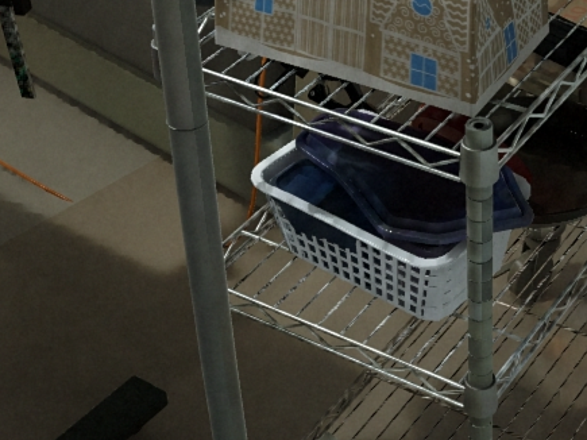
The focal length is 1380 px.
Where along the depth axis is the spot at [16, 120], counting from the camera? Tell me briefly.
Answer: I'd estimate 321cm.
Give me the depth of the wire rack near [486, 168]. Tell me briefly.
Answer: I'd say 126cm.
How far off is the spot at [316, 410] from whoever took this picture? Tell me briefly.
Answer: 240cm, roughly.
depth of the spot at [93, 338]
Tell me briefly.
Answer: The depth is 259cm.
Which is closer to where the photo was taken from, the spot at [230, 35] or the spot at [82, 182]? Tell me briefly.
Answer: the spot at [230, 35]
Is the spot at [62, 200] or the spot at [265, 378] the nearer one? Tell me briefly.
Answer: It looks like the spot at [265, 378] is nearer.
